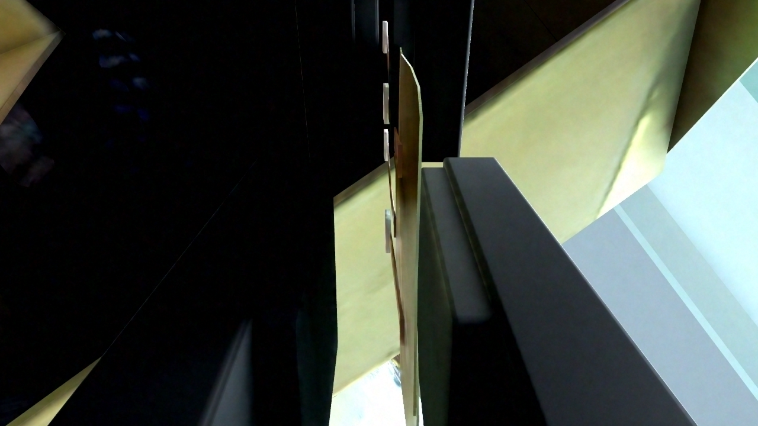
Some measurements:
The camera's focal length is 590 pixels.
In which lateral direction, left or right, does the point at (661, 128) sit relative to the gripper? right
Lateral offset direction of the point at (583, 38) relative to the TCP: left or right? right
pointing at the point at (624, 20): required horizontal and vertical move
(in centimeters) right by 8.8 cm; up by 2.0 cm
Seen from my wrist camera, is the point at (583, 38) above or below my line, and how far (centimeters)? up by 1.4 cm
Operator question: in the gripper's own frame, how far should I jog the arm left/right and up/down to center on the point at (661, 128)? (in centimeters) right by 14.8 cm; down by 4.0 cm
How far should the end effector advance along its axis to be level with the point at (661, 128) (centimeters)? about 23.3 cm
